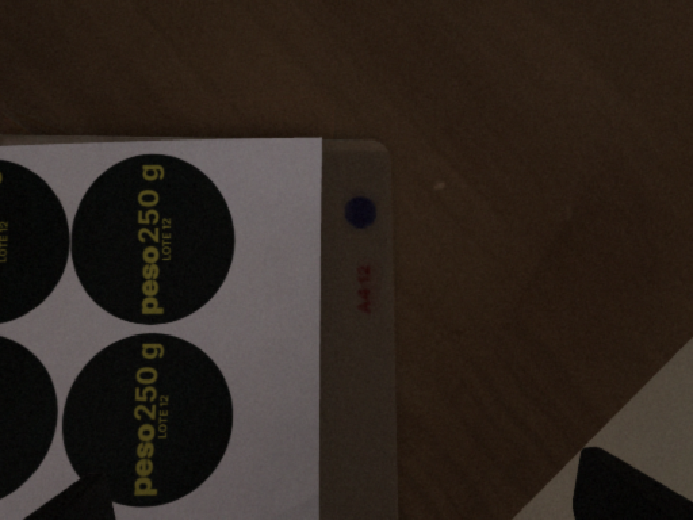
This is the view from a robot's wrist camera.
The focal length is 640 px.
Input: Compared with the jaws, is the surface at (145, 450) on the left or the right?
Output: Left
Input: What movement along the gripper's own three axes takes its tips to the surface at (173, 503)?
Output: Left: 5.8 centimeters, down: 8.9 centimeters, forward: 8.6 centimeters
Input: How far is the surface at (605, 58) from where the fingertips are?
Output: 24.0 centimeters
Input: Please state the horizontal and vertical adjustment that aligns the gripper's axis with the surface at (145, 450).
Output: Left: 6.9 centimeters, down: 7.4 centimeters
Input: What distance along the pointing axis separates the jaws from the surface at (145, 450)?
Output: 9.7 centimeters
